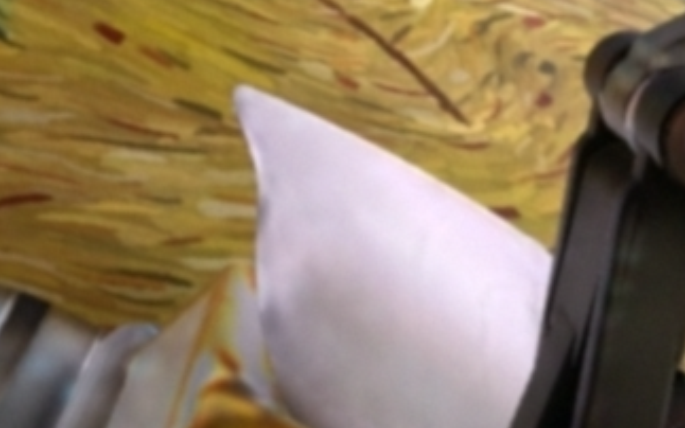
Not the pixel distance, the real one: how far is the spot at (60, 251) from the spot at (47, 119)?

58 millimetres.

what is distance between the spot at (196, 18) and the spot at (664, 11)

308 millimetres.

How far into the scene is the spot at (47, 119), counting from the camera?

419 millimetres.

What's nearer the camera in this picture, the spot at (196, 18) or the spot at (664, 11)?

The spot at (196, 18).

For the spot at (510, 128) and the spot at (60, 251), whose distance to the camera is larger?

The spot at (510, 128).

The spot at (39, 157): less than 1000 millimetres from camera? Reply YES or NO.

YES.

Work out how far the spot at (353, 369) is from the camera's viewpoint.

260 millimetres.

